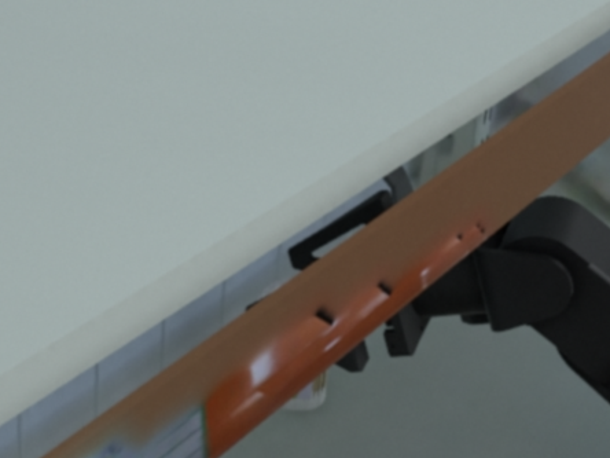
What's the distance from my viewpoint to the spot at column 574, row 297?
approx. 783 mm
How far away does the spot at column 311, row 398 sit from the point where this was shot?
approx. 989 mm
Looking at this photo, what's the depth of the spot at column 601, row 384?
approx. 808 mm
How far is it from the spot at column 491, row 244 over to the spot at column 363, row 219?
approx. 104 mm
